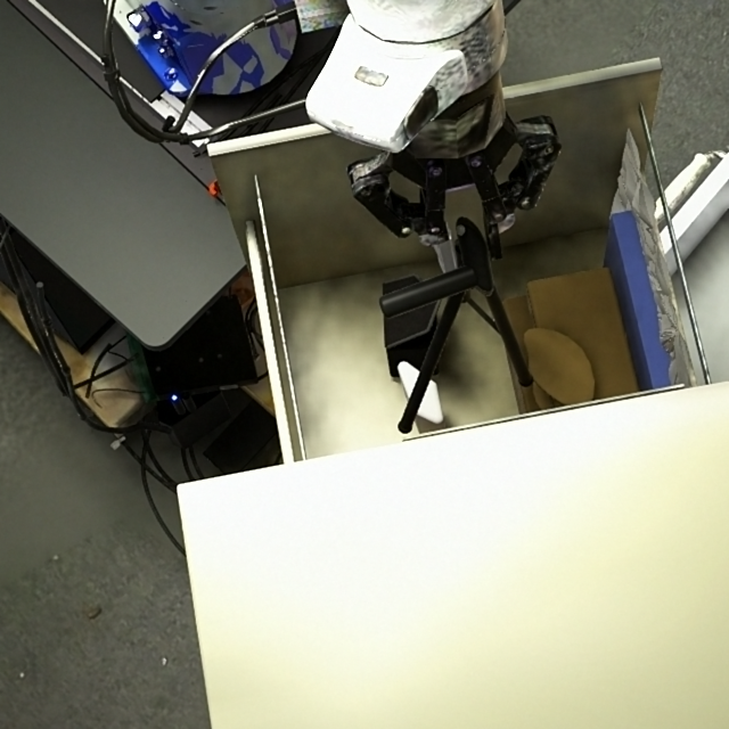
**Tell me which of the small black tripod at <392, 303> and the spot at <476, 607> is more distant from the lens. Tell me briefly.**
The small black tripod at <392, 303>.

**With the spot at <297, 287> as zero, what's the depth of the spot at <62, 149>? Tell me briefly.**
0.4 meters.

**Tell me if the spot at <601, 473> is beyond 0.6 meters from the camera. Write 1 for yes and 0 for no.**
1

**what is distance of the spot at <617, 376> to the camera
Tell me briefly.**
1.4 meters.

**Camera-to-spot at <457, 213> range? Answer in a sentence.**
The spot at <457, 213> sits about 1.5 meters away.

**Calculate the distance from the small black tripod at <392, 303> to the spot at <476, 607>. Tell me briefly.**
Straight line: 0.4 meters.

